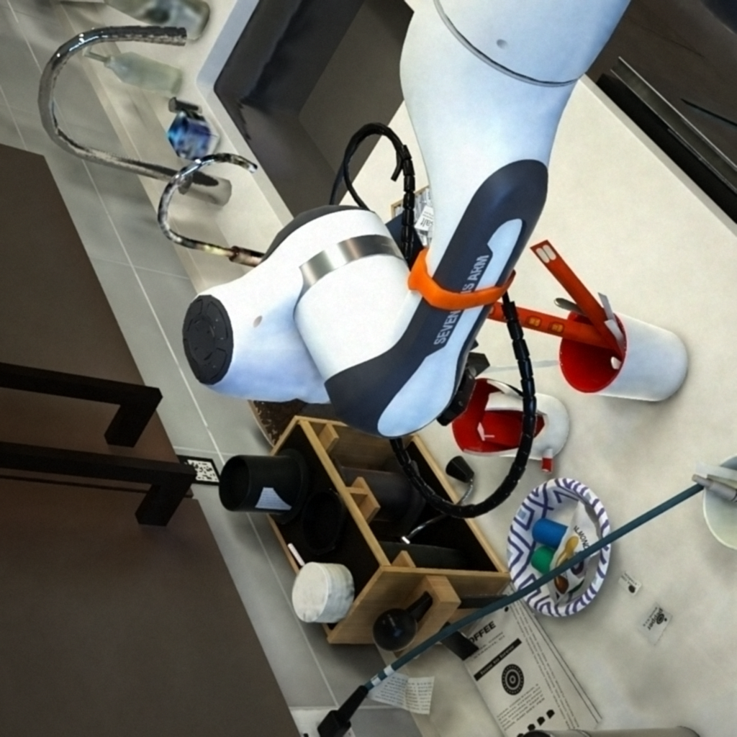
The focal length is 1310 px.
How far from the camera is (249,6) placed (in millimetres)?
2244

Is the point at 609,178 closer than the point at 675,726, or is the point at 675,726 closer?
the point at 675,726

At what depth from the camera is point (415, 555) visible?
152.2 centimetres

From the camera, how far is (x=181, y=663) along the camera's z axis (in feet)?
2.76

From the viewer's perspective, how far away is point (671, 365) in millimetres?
1363

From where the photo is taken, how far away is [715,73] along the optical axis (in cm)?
231.2

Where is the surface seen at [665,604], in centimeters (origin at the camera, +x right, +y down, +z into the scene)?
(31.0, 24.6, 136.2)

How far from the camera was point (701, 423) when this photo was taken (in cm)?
136.2

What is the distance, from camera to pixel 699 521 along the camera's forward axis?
4.414 feet

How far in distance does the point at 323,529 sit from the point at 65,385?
634mm

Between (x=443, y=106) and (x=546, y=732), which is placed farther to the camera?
(x=546, y=732)

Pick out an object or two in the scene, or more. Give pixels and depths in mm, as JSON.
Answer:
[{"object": "blue cable", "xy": [409, 699], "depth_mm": 1404}, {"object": "pale green bottle", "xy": [168, 84], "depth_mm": 2315}, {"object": "black container", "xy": [245, 481], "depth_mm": 1528}]

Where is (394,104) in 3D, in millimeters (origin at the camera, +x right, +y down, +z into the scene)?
(43, -449, 2222)

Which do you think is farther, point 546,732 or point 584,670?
point 584,670

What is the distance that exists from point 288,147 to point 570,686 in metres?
1.19

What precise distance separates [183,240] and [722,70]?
1174 mm

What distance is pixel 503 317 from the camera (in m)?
1.35

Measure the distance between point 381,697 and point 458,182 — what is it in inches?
27.72
